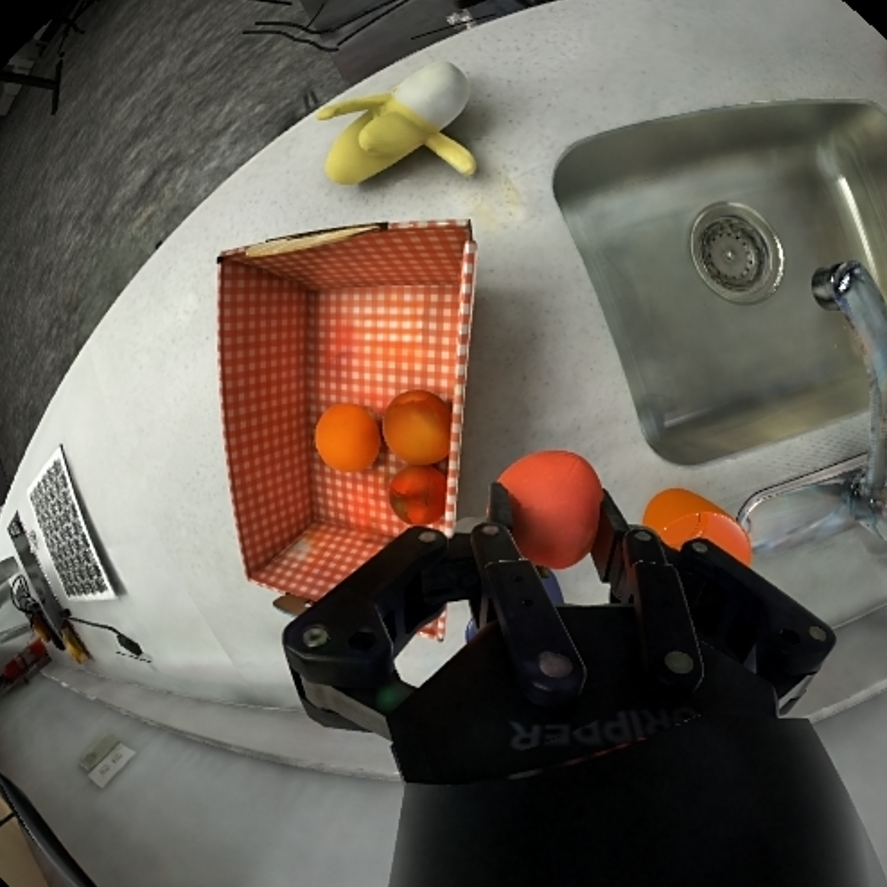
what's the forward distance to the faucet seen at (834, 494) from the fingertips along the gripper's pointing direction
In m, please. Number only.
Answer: 0.081
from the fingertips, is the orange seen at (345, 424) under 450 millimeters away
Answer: yep
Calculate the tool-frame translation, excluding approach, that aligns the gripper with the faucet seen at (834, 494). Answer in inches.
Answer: right 10.2 and down 1.3
